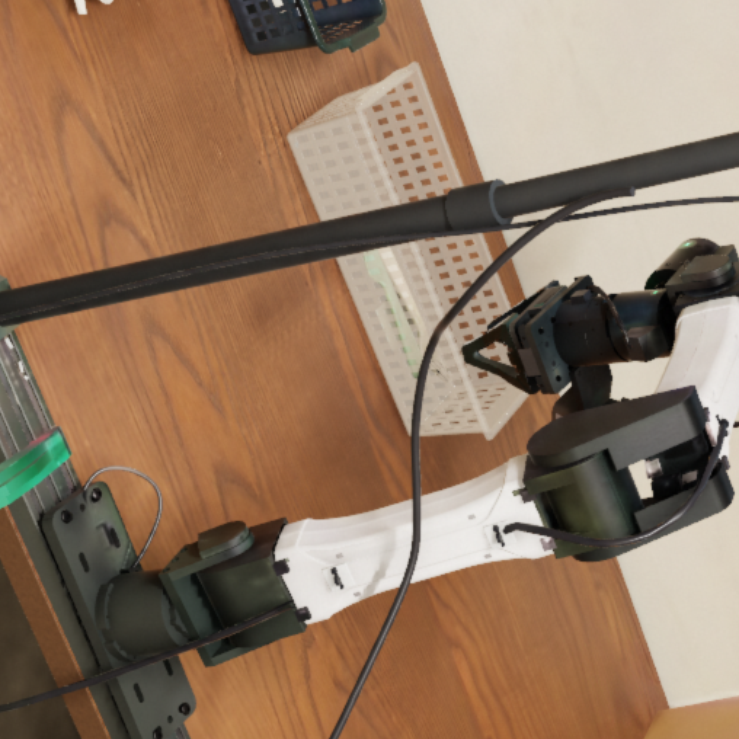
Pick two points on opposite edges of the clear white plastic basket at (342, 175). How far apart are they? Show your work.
Real size ≈ 14.2 cm
Edge pixels: (302, 177), (440, 123)
Size in pixels = √((440 - 302)² + (177 - 123)²) = 148 px
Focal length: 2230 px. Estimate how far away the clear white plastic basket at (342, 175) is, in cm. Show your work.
Distance = focal length · real size / size in pixels = 2230 · 14.2 / 148 = 214.0 cm
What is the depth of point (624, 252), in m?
2.287
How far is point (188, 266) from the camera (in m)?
1.482
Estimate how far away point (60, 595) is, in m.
1.637
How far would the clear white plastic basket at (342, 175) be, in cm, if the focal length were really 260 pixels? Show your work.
Distance = focal length · real size / size in pixels = 260 · 14.2 / 148 = 24.9 cm
